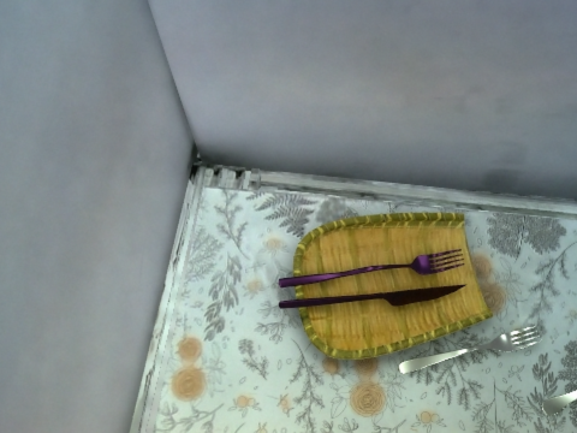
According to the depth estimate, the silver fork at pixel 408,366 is 1038 mm from the camera.
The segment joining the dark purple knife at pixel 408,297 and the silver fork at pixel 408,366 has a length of 77 mm.
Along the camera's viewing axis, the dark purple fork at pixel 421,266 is 1075 mm out.
